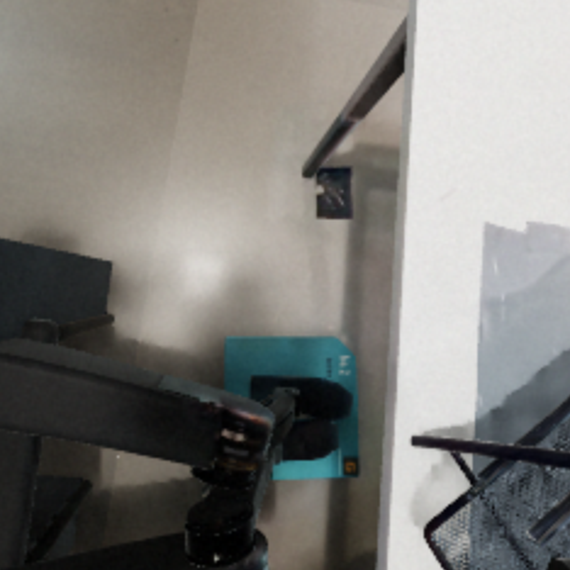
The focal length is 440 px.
- the teal box @ <237, 373> depth (from camera): 43 inches.
- measured depth of pixel <25, 488>: 26 inches.
- direct distance the teal box @ <237, 373>–pixel <25, 488>: 20 inches.
- which nearer pixel <101, 45> vs pixel <420, 64>: Pixel <420, 64>.
- Distance (pixel <15, 161>, pixel <459, 347>): 44 inches.
- distance camera to pixel <227, 1>: 44 inches.
